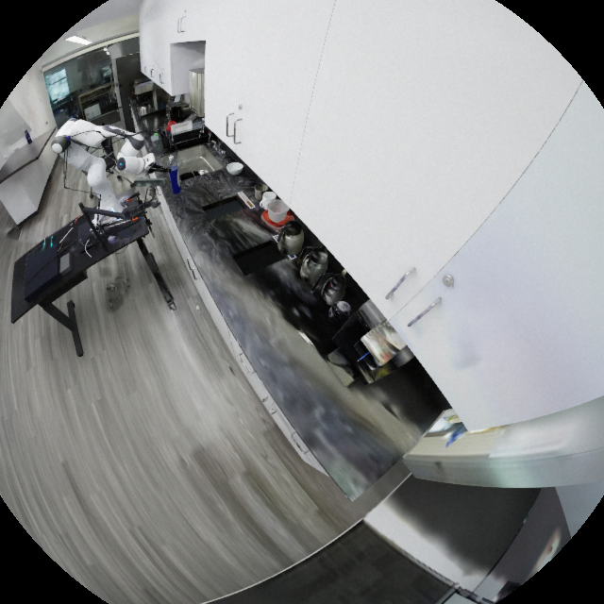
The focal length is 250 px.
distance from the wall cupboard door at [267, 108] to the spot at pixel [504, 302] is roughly 30.5 inches
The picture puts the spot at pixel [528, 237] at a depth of 9.5 inches.
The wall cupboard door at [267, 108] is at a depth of 22.7 inches.
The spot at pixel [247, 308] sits 41.6 inches from the camera.
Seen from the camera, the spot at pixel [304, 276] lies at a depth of 45.5 inches.
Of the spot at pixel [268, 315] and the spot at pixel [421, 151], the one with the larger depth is the spot at pixel [268, 315].
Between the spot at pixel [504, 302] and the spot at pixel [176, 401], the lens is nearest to the spot at pixel [504, 302].
